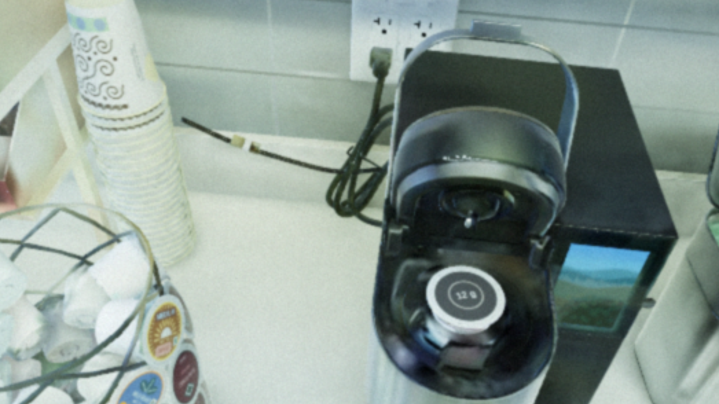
Q1. Measure the straight-line distance from the coffee pod at column 145, row 379 to the point at column 536, row 52. In meters, please. Number only.
A1. 0.544

Q2. Is the point at column 659, row 109 at a shallower depth than the point at column 613, row 194? Answer yes or no.
A2. no

Q3. I need to know: is the point at column 260, row 135 over 0.4 metres from the camera? Answer yes or no.
A3. yes

Q4. How far back from the lens is the coffee pod at column 145, row 379 in meters? Number only.
A4. 0.450

Q5. Would you say the point at column 274, row 275 sits under 2 metres away from the camera? Answer yes or no.
A5. yes

Q6. Compare the depth of the point at column 536, row 52 and the point at column 419, row 254. Which is farther?
A6. point at column 536, row 52

Q7. Estimate how far from the lens the point at column 465, row 341 is. In meters, please. Number only.
A7. 0.398

